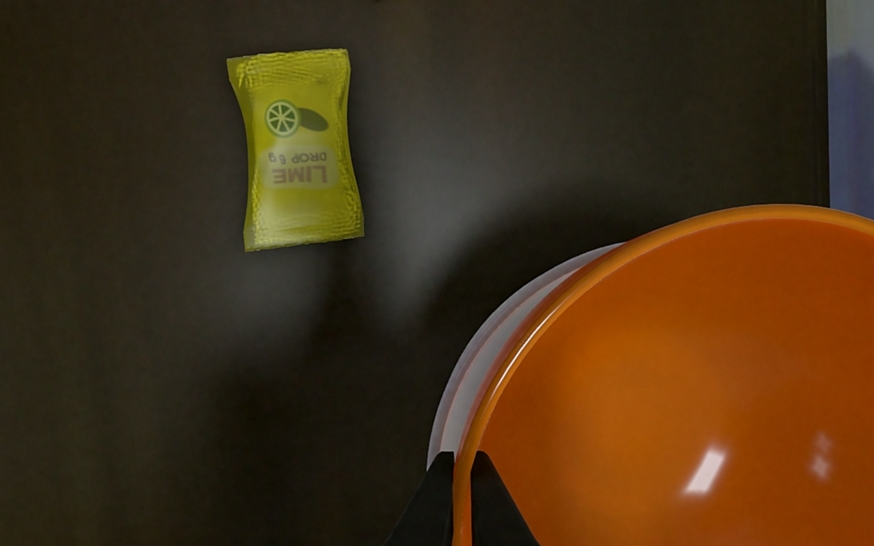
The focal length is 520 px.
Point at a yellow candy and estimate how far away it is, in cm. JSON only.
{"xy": [300, 132], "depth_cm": 16.0}
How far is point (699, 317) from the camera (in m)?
0.137
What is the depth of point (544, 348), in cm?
12.9
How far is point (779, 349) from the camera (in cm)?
13.5
